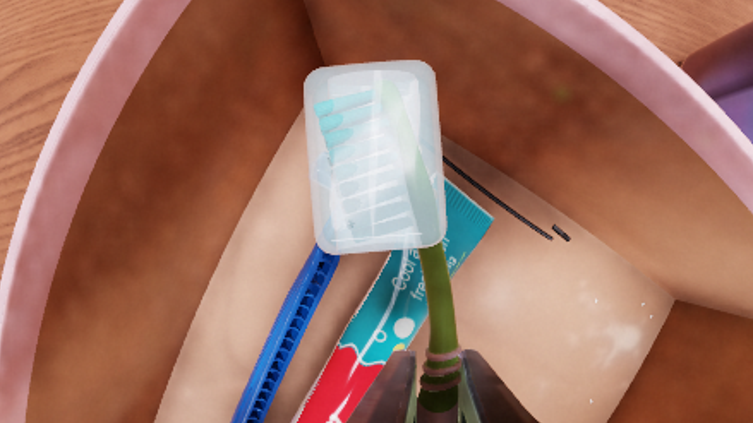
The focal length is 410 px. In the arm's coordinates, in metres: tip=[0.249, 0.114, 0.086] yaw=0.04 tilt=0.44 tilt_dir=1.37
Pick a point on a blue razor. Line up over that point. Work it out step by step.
Blue razor: pixel (294, 326)
Where the gripper would land: (415, 333)
Offset right in the picture: about -0.042 m
Offset up in the picture: about 0.004 m
Picture right, in the arm's axes = (cos(yaw), sin(yaw)) = (cos(0.04), sin(0.04)) = (0.999, 0.040)
Picture up, in the arm's axes = (-sin(yaw), cos(yaw)) = (-0.040, 0.999)
Move = offset right * picture right + offset up * picture up = -0.042 * (0.999, 0.040) + 0.004 * (-0.040, 0.999) = (-0.042, 0.002) m
Goal = tip + move = (0.249, 0.114) + (-0.042, 0.002) = (0.207, 0.116) m
Distance to move = sqrt((-0.042)^2 + 0.002^2) = 0.042 m
Lined up already (within 0.02 m)? 0.042 >= 0.02, so no
